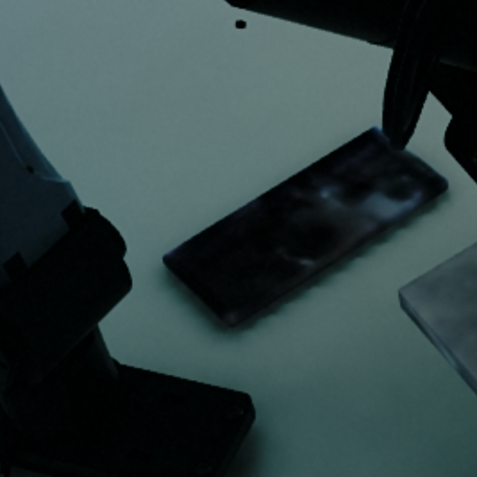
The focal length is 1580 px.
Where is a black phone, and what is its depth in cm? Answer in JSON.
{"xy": [327, 211], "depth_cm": 97.3}
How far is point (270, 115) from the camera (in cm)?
105.2
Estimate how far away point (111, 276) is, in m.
0.78
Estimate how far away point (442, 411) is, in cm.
87.6
